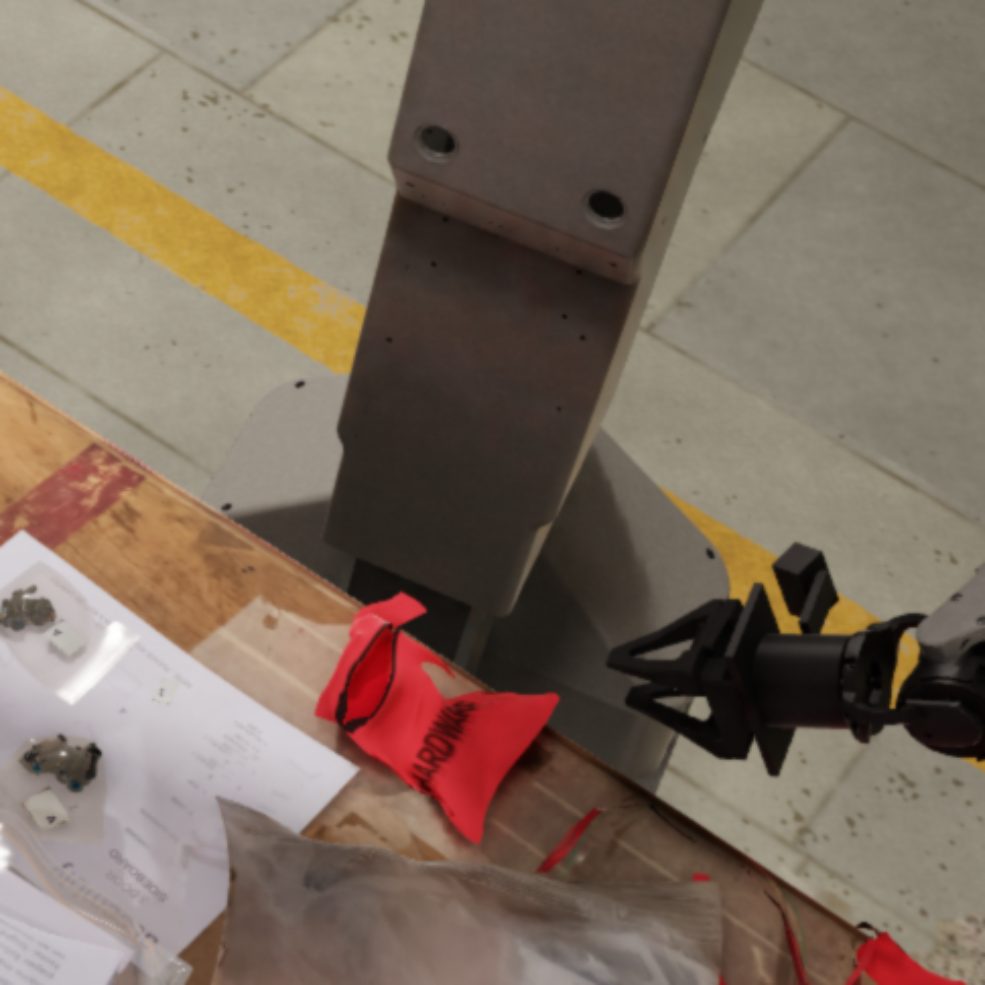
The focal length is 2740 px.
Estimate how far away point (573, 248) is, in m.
1.865
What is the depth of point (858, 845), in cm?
281.4
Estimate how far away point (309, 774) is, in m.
1.823
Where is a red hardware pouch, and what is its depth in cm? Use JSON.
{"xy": [368, 677], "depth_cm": 186.8}
